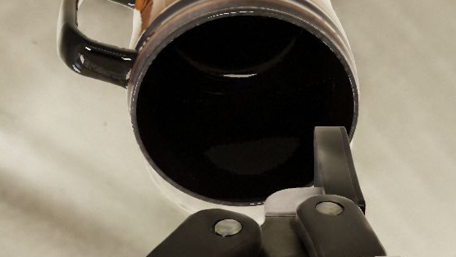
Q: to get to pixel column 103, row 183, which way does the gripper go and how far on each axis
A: 12.7 centimetres left, 10.9 centimetres down, 20.2 centimetres forward
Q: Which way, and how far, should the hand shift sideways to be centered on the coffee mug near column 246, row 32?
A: 4.5 centimetres left
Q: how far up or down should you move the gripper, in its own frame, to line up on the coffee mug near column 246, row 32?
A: 1.7 centimetres down
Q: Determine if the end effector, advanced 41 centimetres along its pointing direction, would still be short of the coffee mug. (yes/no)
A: no
